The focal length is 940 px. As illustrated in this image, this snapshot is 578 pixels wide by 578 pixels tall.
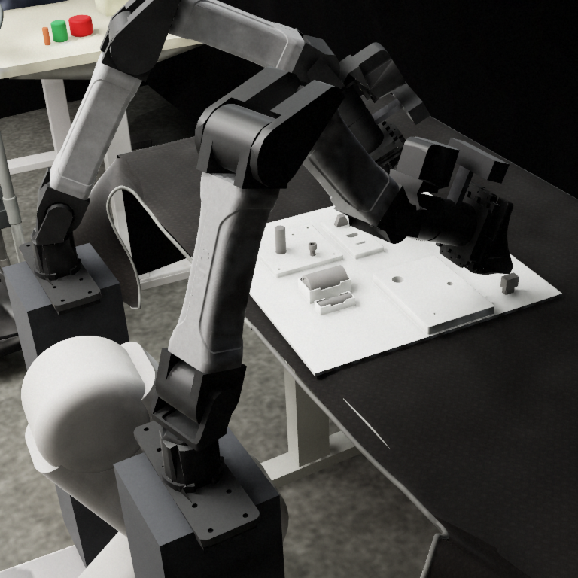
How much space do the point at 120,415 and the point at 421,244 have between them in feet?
1.743

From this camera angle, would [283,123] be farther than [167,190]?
No

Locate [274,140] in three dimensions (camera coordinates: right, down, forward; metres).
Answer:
(-0.014, -0.138, 0.868)

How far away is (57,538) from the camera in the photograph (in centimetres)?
201.4

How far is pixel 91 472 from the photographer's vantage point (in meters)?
1.223

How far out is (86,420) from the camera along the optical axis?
1.177 m

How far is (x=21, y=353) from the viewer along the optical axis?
2580 millimetres

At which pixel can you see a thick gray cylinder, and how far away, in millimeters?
(316, 282), 1305 millimeters

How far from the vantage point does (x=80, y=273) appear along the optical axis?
139.0 cm

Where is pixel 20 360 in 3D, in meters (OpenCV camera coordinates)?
(-0.729, 0.195, 2.551)

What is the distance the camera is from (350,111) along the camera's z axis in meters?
1.333

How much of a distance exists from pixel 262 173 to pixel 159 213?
0.722 meters

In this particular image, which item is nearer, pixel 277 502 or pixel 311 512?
pixel 277 502

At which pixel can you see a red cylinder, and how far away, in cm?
(80, 27), 245.8 cm

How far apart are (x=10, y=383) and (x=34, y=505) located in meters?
0.469

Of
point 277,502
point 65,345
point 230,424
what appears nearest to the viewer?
point 277,502

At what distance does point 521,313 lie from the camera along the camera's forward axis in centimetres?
128.0

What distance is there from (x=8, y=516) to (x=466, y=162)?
140.0cm

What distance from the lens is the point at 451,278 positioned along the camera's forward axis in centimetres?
132.6
